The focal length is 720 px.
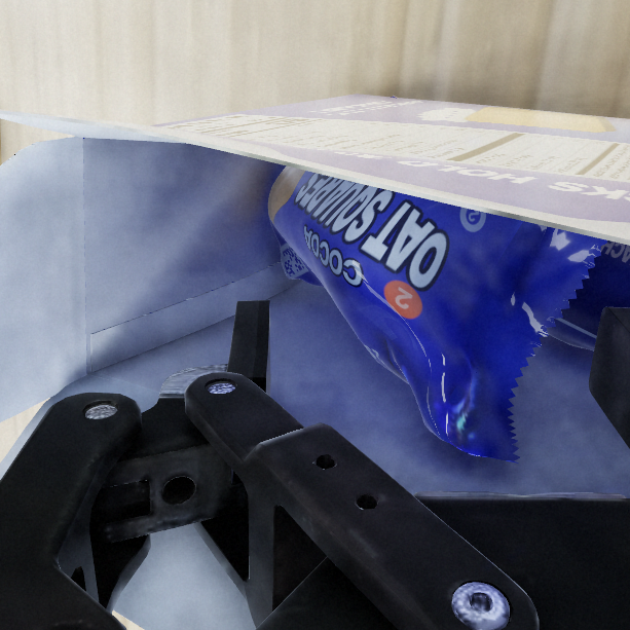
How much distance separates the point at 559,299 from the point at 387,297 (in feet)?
0.119

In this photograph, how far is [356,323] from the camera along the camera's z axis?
0.520 feet

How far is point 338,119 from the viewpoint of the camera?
0.568ft

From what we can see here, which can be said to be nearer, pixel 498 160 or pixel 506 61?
pixel 498 160

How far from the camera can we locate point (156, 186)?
0.569 feet

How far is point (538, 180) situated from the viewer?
93 mm

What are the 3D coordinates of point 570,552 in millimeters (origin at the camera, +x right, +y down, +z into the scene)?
(31, 29, 87)

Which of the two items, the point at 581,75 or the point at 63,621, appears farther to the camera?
the point at 581,75

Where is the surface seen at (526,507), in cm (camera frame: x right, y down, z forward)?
(2.8, 2.5, 9.4)

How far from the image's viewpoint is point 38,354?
0.159 m

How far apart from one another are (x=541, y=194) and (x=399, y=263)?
2.46 inches

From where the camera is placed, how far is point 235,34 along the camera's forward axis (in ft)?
0.901

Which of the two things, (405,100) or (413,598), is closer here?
(413,598)

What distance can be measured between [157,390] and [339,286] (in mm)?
49

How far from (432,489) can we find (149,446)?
6.0 centimetres

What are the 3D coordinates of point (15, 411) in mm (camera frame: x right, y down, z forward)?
(-65, 21, 157)

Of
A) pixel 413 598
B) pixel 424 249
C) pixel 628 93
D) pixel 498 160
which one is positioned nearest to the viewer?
pixel 413 598

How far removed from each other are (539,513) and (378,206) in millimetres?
77

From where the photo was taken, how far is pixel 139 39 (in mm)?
298

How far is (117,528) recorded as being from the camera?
11.2cm

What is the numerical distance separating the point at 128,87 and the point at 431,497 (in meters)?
0.263

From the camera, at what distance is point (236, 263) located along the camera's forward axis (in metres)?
0.217

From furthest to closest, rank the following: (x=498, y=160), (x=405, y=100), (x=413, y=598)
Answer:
(x=405, y=100) > (x=498, y=160) > (x=413, y=598)
